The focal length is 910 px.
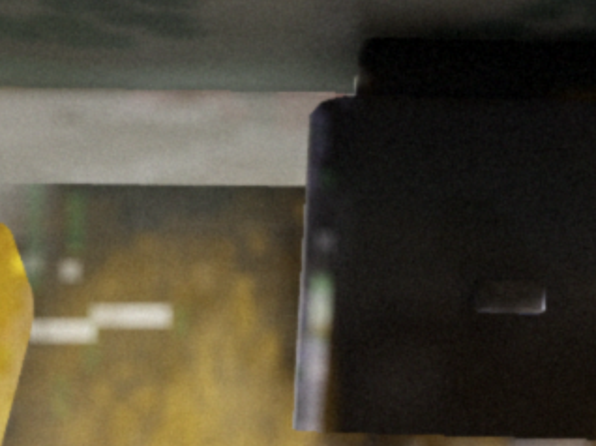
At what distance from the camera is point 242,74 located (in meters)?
0.13

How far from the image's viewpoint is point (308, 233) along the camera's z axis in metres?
0.11

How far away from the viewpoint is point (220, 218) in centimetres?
13.4

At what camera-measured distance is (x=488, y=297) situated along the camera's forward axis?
102 millimetres

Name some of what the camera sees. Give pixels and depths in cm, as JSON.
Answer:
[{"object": "small black box", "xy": [580, 223], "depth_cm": 10.5}]

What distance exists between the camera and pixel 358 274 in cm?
10.6

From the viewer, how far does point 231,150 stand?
215 mm

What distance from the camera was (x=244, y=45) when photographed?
0.12 metres

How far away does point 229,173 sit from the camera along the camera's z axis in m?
0.24
